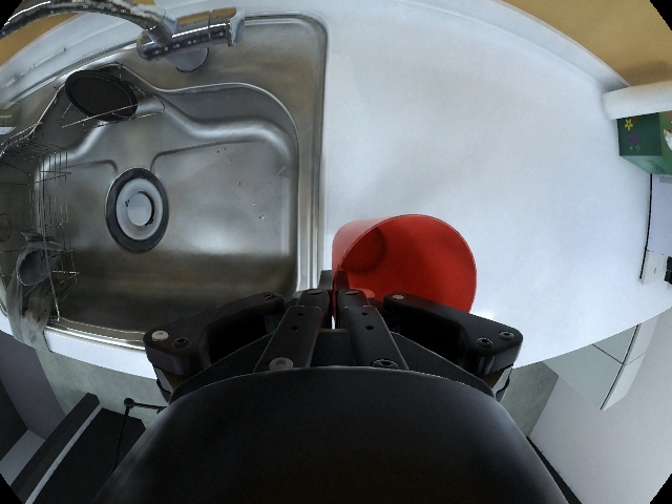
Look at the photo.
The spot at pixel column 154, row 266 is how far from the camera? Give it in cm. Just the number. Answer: 52.2
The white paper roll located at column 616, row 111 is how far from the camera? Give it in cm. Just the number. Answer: 30.4
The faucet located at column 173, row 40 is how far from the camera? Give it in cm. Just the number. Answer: 20.8
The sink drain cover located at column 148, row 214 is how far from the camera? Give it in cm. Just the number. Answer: 52.4
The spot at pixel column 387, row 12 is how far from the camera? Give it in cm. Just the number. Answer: 28.4
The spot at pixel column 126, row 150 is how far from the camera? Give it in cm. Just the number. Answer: 46.8
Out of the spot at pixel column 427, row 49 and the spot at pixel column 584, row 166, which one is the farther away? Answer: spot at pixel column 584, row 166
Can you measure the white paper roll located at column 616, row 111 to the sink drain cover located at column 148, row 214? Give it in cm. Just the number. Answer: 104.9
